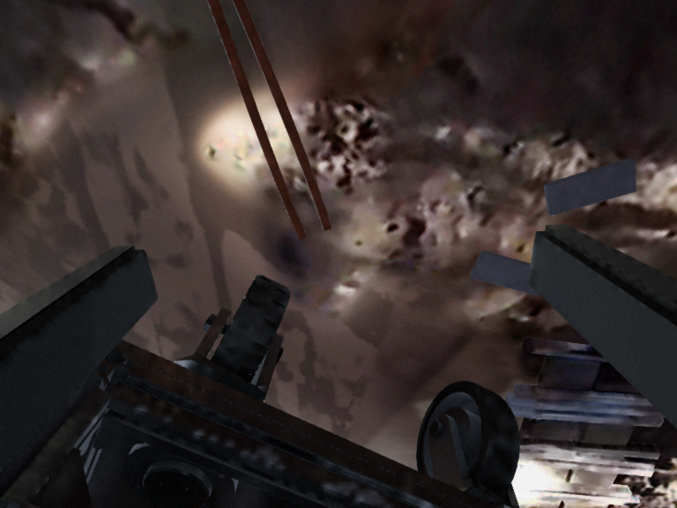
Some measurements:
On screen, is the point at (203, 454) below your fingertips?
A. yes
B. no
A
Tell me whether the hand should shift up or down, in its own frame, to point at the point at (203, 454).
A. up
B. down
B
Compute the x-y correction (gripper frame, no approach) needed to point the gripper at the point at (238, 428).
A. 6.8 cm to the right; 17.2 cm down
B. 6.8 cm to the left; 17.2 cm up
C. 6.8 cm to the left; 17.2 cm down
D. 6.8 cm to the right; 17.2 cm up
C
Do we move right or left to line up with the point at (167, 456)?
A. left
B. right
A
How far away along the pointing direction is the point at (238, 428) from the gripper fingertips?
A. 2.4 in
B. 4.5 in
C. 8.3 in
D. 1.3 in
B
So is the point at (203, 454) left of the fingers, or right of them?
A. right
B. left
B
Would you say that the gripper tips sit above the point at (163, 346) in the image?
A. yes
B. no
A
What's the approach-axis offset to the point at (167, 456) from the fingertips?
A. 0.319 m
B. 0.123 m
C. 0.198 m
B
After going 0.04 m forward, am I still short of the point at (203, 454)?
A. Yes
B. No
A
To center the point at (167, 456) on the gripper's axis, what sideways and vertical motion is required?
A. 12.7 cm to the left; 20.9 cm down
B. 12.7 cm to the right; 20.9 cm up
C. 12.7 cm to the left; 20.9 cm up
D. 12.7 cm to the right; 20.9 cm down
A
